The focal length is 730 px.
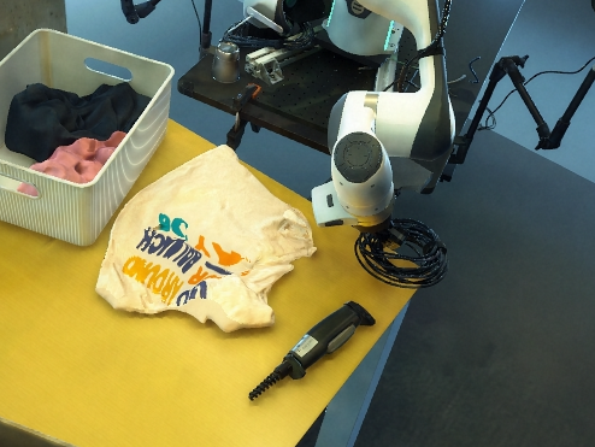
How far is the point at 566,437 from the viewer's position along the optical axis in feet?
6.915

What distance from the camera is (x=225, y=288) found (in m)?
1.227

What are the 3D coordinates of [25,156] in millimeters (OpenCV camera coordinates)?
(-525, -130, 1435)

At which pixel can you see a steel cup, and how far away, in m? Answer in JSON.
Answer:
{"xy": [222, 68], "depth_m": 1.594}

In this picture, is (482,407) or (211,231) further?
(482,407)

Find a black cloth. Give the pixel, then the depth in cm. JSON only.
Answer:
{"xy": [51, 118], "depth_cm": 135.8}

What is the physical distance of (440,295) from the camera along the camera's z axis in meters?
2.421

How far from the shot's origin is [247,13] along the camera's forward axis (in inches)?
65.37

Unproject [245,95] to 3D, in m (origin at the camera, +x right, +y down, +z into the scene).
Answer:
(-0.108, -0.265, 1.526)

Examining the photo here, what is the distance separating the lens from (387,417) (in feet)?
6.786

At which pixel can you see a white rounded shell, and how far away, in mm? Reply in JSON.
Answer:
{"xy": [274, 12], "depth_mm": 1609}

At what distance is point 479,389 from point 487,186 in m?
0.959

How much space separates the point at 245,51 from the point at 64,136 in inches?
20.84

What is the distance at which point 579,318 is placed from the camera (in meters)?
2.443

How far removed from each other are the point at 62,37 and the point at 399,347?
52.47 inches

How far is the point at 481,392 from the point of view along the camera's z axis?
2176 mm

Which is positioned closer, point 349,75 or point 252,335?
point 252,335

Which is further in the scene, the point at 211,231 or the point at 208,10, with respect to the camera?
the point at 208,10

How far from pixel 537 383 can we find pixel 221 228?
1.317m

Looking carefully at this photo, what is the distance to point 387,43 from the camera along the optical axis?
167.8cm
